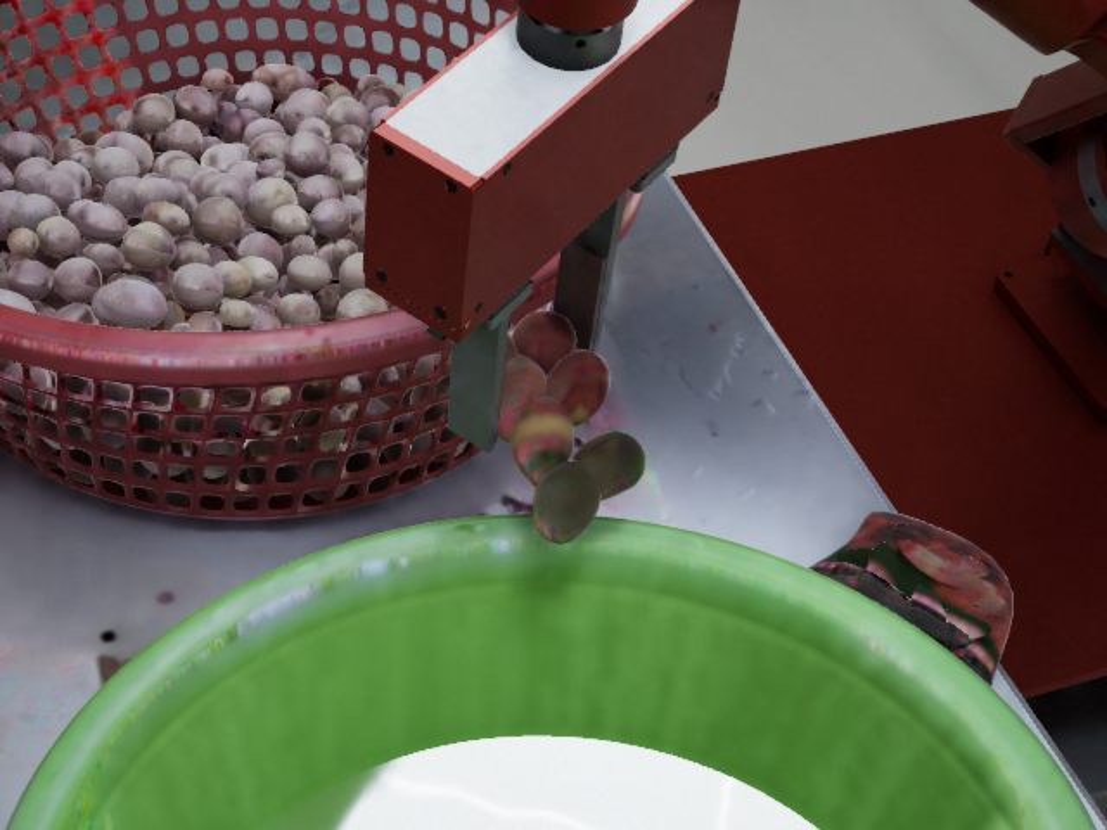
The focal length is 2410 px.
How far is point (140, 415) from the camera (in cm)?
106.2
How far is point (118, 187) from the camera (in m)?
1.152
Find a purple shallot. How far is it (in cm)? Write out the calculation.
Position in the image: (134, 310)
Edge pixels: (97, 300), (167, 307)
Span in the image = √((167 - 97)² + (307 - 300)²) = 70 px
Physical span ≈ 3.1 cm
Distance from the camera = focal length × physical span / span in the image = 2410 × 3.1 / 70 = 106.7 cm
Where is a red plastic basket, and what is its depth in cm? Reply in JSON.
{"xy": [191, 370], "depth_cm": 99.0}
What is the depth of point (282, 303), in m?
1.093
